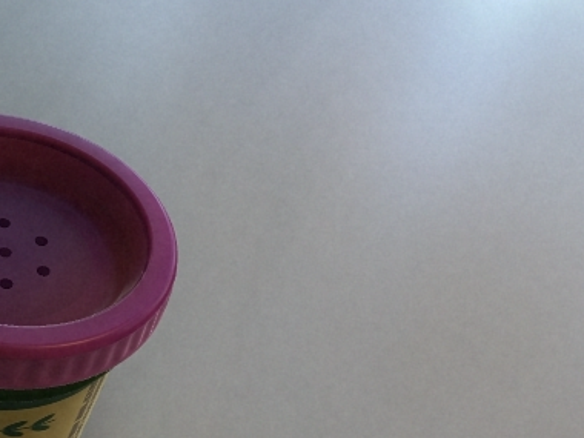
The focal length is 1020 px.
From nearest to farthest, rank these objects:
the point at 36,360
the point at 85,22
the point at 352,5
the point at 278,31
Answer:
the point at 36,360
the point at 85,22
the point at 278,31
the point at 352,5

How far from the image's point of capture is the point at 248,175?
0.272 metres

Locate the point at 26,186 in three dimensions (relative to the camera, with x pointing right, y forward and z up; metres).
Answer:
(-0.044, 0.168, 0.005)

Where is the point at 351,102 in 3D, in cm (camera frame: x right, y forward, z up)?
(1.8, 31.7, 3.6)

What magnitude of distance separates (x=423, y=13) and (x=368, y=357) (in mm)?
184

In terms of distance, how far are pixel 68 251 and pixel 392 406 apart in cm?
9.6

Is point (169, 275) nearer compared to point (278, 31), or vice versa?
point (169, 275)

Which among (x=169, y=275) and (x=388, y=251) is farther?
(x=388, y=251)

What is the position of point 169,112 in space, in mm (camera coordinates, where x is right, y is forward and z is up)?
(-33, 280, 29)

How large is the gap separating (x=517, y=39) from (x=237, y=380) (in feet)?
0.742

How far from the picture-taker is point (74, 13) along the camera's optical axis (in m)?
0.300

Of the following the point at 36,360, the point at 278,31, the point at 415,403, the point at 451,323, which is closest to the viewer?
the point at 36,360

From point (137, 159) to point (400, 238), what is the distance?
2.87 inches

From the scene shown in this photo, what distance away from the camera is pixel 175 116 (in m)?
0.280

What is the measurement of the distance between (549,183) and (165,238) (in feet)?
0.634

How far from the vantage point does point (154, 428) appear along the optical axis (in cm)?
20.1

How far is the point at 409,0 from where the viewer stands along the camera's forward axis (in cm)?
38.5

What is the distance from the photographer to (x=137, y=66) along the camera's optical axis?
0.956ft

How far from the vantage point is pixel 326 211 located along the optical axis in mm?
272

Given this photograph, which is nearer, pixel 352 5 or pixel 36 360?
pixel 36 360

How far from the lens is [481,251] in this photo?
11.16 inches

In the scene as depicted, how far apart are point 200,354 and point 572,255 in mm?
130

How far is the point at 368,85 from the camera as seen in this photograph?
1.078ft
